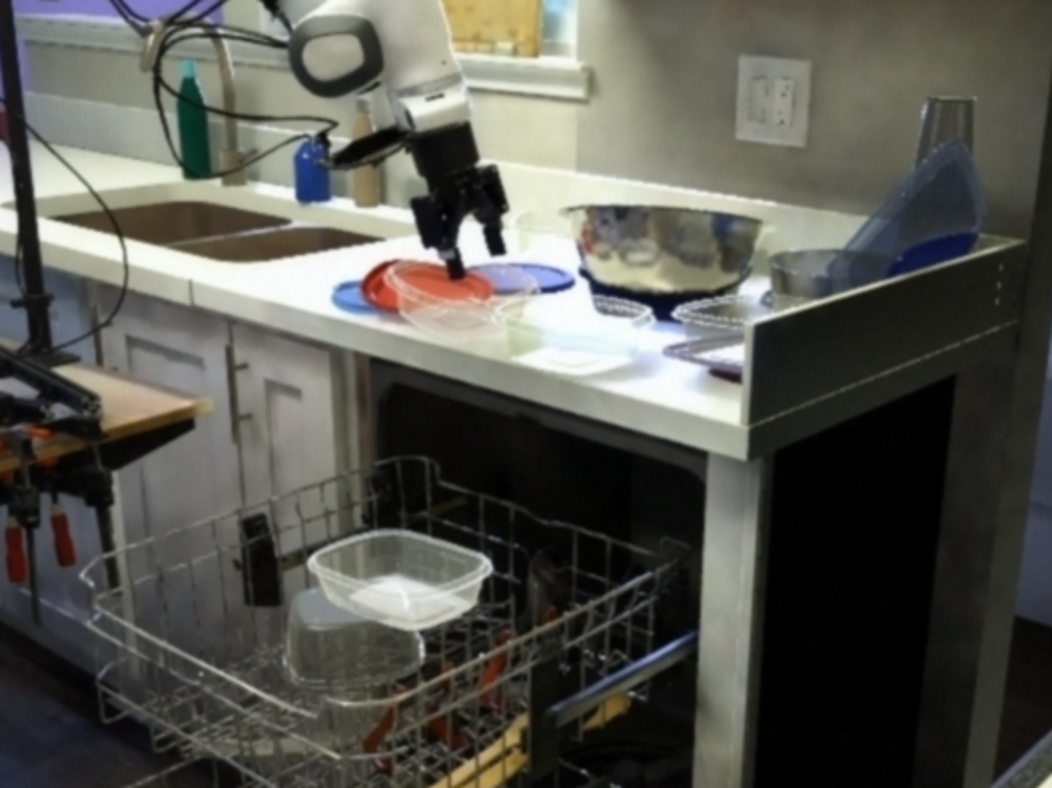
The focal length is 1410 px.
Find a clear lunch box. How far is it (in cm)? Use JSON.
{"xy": [424, 599], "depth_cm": 158.6}
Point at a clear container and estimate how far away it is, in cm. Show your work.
Position in the image: (611, 344)
Endpoints: (507, 334), (640, 334)
Span in the image = 640 - 507 = 133 px
Actual span ~ 15.7 cm
Depth = focal length * actual span / span in the image = 1410 * 15.7 / 133 = 166.4 cm
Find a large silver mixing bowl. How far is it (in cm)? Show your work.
Position in the image: (621, 236)
Endpoints: (577, 245), (754, 255)
Span in the image = sqrt((754 - 577)**2 + (255 - 245)**2) = 177 px
Actual span ~ 22.9 cm
Depth = focal length * actual span / span in the image = 1410 * 22.9 / 177 = 182.4 cm
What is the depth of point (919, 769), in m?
2.252
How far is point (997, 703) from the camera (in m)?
2.235
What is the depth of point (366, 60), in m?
1.523
